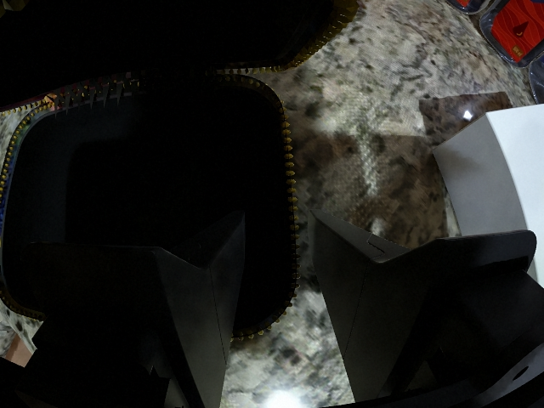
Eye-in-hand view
Pixel (70, 160) is positioned to the gripper's left.
In the gripper's frame, pixel (525, 40) sits relative to its pointing line, up or down, at 12 centimetres up.
Along its own axes, the gripper should go toward pixel (176, 225) by 4 centimetres to the left and 0 centimetres down.
Pixel (525, 40) lies to the gripper's right.
To aim directly at pixel (70, 160), the end effector must shift, in its own camera frame, up.
